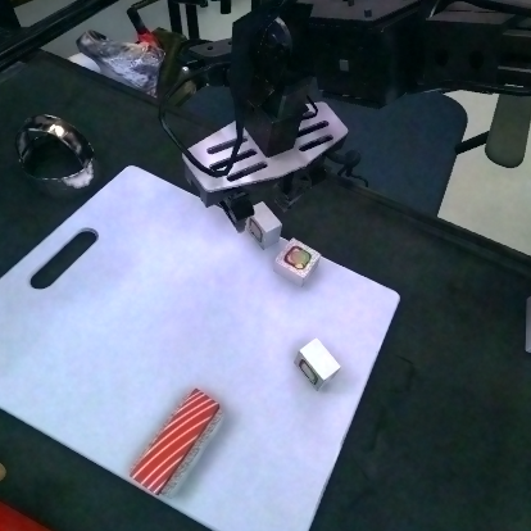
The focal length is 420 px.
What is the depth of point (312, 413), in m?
0.391
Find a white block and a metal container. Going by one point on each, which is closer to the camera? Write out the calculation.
White block: pixel (213, 429), depth ≈ 34.9 cm
Metal container: pixel (69, 137), depth ≈ 44.4 cm
Comparison: 34.9 < 44.4
Closer: white block
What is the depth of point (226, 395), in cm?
38.6
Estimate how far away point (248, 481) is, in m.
0.352
